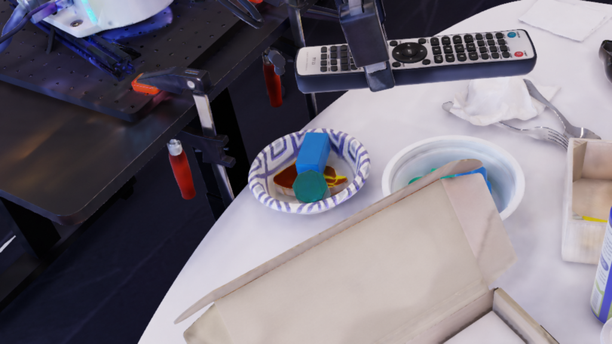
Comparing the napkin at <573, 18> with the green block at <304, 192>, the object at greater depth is the napkin.
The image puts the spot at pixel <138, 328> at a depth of 1.703 m.
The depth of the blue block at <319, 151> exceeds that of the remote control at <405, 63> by 0.265 m.
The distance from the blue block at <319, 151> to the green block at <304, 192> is 0.070 m.
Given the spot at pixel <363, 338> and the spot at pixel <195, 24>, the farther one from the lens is the spot at pixel <195, 24>.
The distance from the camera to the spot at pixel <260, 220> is 0.862 m.
